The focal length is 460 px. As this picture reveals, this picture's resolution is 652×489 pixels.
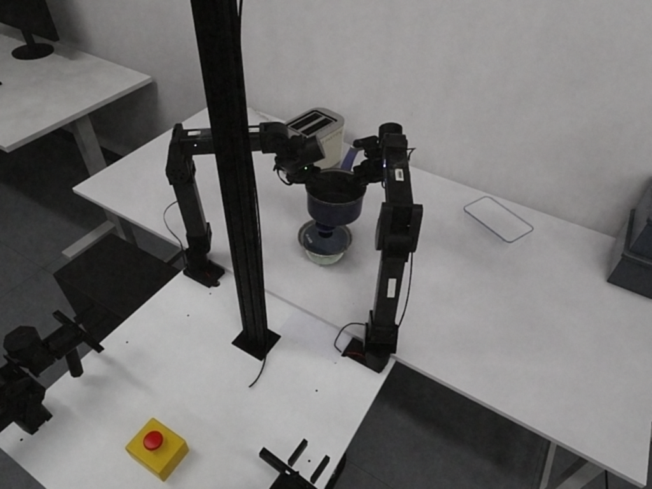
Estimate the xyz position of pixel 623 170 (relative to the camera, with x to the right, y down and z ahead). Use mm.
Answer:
(910, -225, 1393)

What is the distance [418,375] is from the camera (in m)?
1.97

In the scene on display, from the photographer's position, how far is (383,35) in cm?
152.8

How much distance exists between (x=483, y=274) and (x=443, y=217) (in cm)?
26.8

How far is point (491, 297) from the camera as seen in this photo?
1330 millimetres

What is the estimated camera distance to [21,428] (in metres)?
1.02

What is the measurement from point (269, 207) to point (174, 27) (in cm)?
105.2

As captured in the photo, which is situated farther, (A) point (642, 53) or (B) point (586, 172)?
(B) point (586, 172)

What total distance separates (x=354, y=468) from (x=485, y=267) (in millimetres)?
898

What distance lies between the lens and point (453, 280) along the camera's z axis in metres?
1.37

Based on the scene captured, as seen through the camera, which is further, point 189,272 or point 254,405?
point 189,272

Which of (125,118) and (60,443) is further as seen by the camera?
(125,118)

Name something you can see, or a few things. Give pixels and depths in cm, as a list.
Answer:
- storage box (621, 271): 133.4 cm

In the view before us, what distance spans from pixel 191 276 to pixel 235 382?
1.207ft

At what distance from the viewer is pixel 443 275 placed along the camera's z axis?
4.537 ft

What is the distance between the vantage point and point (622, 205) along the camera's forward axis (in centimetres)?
145.7

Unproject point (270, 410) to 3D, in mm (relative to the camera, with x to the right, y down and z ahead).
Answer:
(-131, 395, 1086)

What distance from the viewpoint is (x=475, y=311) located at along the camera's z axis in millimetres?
1290
